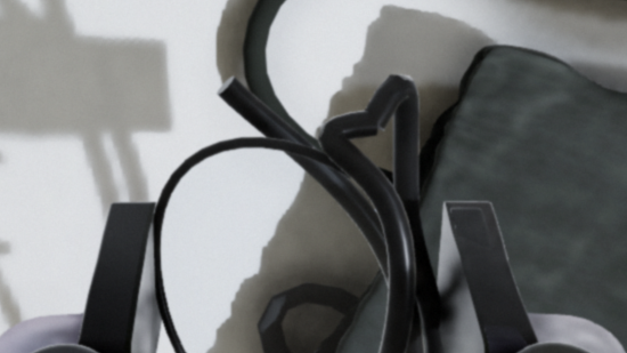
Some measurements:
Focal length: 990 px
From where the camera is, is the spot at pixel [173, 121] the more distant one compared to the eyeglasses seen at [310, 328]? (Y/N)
Y
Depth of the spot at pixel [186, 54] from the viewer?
I'd estimate 21.0 centimetres.
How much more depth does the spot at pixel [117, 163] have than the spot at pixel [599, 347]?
9.2 centimetres, approximately.
